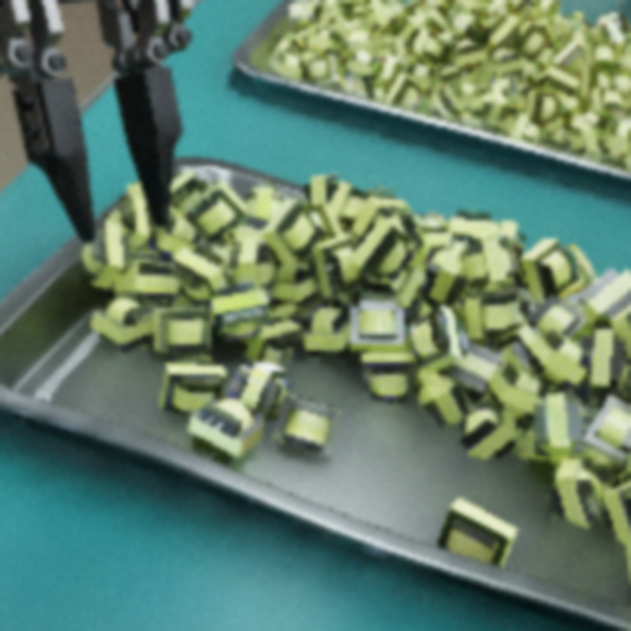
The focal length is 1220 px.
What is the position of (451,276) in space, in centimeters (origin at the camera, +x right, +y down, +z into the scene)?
(6.1, -1.8, 55.5)

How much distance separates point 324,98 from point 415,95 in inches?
2.55

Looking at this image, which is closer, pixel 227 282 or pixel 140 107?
pixel 140 107

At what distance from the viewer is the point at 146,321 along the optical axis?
539 millimetres

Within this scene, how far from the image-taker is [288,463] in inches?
19.39

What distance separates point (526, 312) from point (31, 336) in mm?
230

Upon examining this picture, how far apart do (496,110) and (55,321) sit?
17.85 inches

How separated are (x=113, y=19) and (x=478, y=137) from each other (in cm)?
44.2

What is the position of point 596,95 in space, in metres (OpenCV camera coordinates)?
(0.205, -0.162, 0.899)

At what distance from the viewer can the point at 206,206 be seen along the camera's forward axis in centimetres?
56.4

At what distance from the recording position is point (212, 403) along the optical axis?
0.49 meters

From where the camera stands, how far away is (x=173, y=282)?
0.55 m

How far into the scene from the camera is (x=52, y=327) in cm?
52.9

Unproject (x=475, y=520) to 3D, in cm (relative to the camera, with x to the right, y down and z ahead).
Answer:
(5.8, 7.5, 44.7)

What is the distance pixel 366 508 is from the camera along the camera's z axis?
1.571 feet

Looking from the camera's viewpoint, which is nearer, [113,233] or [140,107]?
[140,107]

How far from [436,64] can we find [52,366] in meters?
0.51

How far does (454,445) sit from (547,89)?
1.492ft

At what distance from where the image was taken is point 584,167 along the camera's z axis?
0.86 metres

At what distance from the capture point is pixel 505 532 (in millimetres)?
444
